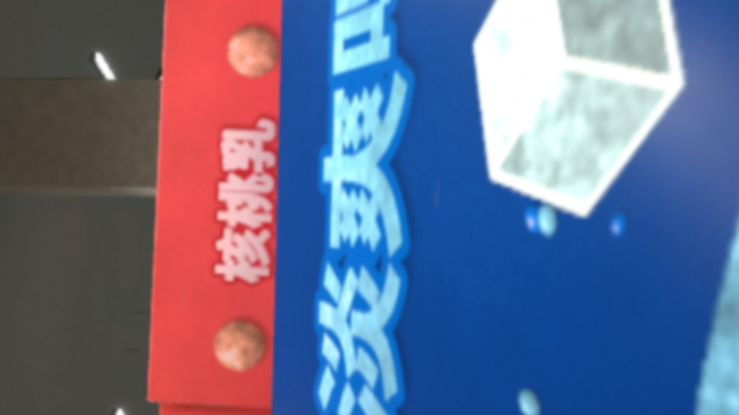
- Please tell me the depth of point column 320, row 226 as seen from the camera.
- 27.8 cm
- In this picture, how far from the camera is point column 584, row 13?
- 16.8 cm
- What is the range offset of point column 161, row 148 behind point column 453, row 321?
- 51.8 cm
- Can you tell how far point column 639, row 329 is from the camera?
- 15.3 cm
- Which one is closer up, point column 549, row 409 or point column 194, row 302?
- Point column 549, row 409
- How far is point column 194, row 302 located from point column 161, row 148?
- 13.4 cm
